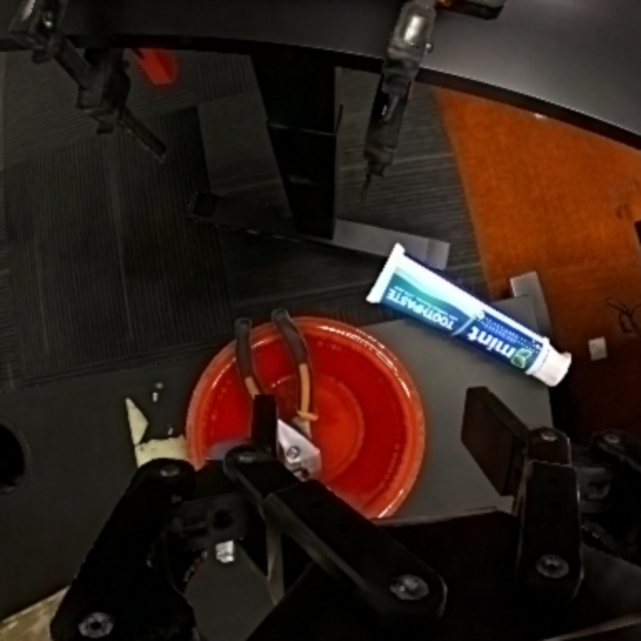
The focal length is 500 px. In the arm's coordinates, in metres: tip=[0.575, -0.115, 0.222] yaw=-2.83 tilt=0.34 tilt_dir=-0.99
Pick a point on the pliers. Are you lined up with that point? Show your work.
Pliers: at (308, 457)
Going straight down, the gripper lands at: (342, 376)
Offset right in the picture ≈ -0.028 m
Offset up in the picture ≈ -0.062 m
Picture right, in the arm's axes = (cos(yaw), sin(yaw)) = (cos(-2.83), sin(-2.83)) = (-0.952, -0.307)
Picture up, in the arm's axes = (-sin(yaw), cos(yaw)) = (0.307, -0.952)
Move = offset right × picture right + offset up × picture up = -0.028 × (-0.952, -0.307) + (-0.062) × (0.307, -0.952) = (0.008, 0.068) m
New position = tip + move = (0.575, -0.115) + (0.008, 0.068) = (0.583, -0.047) m
Length of the move = √(0.008² + 0.068²) = 0.068 m
Lined up (within 0.02 m)? 0.068 ≥ 0.02, so no
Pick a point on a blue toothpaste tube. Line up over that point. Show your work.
Blue toothpaste tube: at (448, 298)
Going straight down, the gripper lands at: (342, 376)
Offset right in the picture ≈ 0.084 m
Offset up in the picture ≈ 0.058 m
Picture right, in the arm's axes = (cos(yaw), sin(yaw)) = (cos(-2.83), sin(-2.83)) = (-0.952, -0.307)
Picture up, in the arm's axes = (-sin(yaw), cos(yaw)) = (0.307, -0.952)
Move = offset right × picture right + offset up × picture up = 0.084 × (-0.952, -0.307) + 0.058 × (0.307, -0.952) = (-0.062, -0.081) m
New position = tip + move = (0.575, -0.115) + (-0.062, -0.081) = (0.513, -0.196) m
Length of the move = √((-0.062)² + (-0.081)²) = 0.102 m
Already lined up (within 0.02 m)? 0.102 ≥ 0.02, so no
